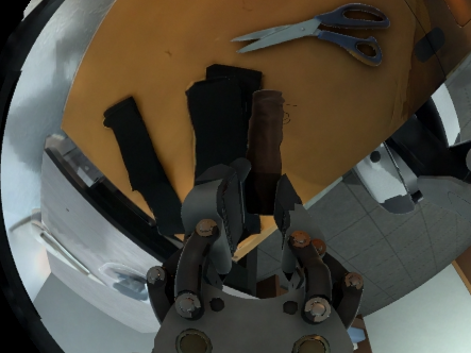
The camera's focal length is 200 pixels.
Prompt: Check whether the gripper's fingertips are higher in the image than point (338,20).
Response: No

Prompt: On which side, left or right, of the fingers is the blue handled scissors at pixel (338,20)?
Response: Right

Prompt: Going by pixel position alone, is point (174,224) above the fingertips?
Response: No

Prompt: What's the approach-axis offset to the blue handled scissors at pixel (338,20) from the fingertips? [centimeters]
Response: Approximately 14.4 cm

